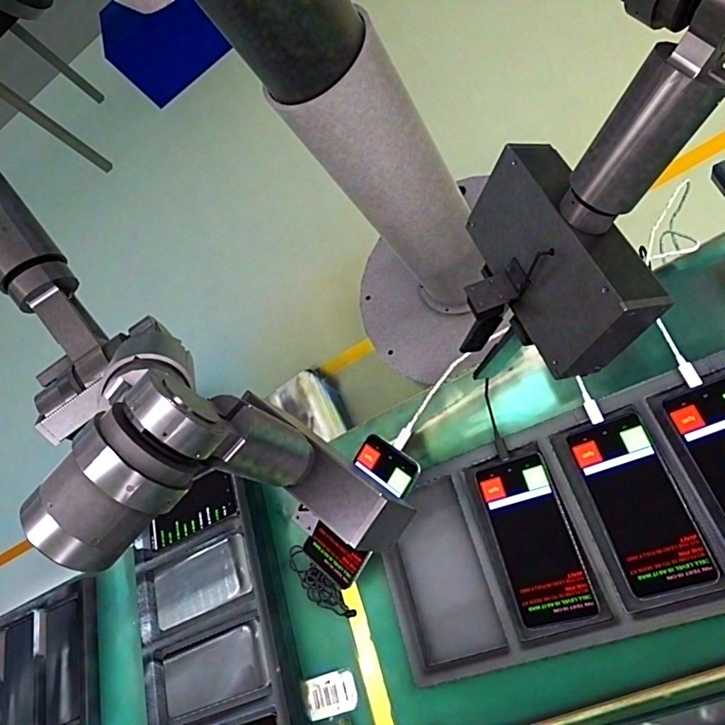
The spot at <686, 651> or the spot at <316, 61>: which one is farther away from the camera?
The spot at <316, 61>.

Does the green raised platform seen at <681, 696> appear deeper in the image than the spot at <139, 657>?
No.

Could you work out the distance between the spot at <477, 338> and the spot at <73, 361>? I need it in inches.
16.3 in.

